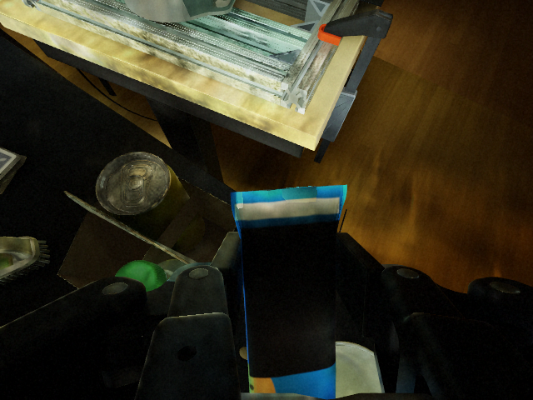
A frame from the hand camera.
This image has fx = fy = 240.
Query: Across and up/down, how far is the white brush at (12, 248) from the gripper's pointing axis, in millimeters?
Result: 277 to the left, then 56 down
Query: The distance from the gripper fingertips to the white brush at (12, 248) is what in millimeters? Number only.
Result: 314
